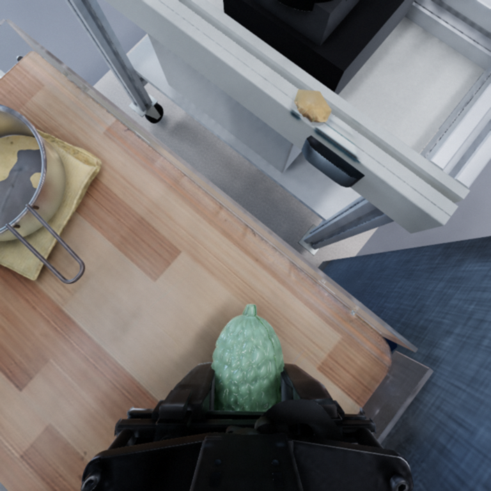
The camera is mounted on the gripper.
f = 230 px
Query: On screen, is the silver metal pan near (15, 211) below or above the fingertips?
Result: above
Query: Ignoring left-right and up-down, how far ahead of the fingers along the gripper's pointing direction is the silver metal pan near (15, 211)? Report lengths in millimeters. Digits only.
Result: 25
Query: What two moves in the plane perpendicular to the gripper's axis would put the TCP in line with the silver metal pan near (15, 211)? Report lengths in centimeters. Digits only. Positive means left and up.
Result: (17.6, 11.0)
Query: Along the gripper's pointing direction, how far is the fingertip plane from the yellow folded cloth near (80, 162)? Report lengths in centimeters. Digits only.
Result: 2.4
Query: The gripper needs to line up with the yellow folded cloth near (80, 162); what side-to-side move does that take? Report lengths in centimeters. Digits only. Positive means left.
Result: 12.9
